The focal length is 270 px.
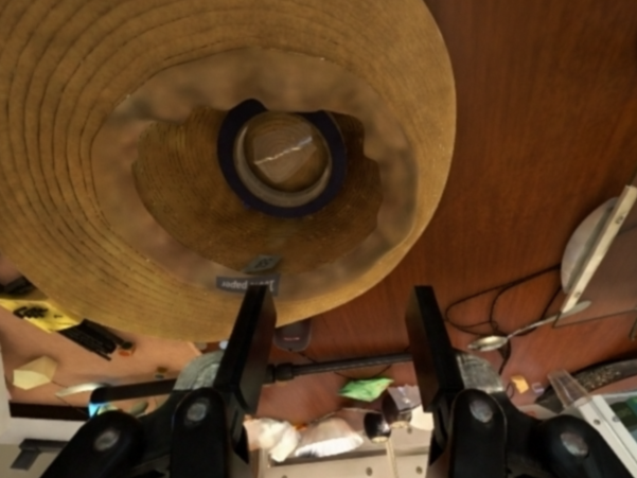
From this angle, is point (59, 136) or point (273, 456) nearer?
point (59, 136)

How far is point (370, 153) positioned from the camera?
0.572 ft

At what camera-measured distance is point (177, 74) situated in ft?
0.492

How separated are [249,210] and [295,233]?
54mm

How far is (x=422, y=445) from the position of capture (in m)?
1.408

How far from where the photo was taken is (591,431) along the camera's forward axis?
5.3 cm

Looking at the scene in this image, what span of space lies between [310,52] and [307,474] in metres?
1.794

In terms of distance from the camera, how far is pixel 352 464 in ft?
4.406

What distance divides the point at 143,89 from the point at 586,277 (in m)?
0.463

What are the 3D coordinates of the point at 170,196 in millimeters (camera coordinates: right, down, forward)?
(-126, -35, 253)

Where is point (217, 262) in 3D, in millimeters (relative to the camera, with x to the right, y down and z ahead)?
(-86, 22, 248)

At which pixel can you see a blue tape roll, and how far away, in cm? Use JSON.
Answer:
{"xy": [275, 207], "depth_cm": 26.7}

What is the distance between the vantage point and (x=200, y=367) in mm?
79

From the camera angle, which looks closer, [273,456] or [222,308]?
[222,308]

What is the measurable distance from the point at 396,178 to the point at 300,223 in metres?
0.143

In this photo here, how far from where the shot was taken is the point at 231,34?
0.464ft

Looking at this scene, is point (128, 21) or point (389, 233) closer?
point (128, 21)

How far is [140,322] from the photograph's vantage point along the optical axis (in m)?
0.222
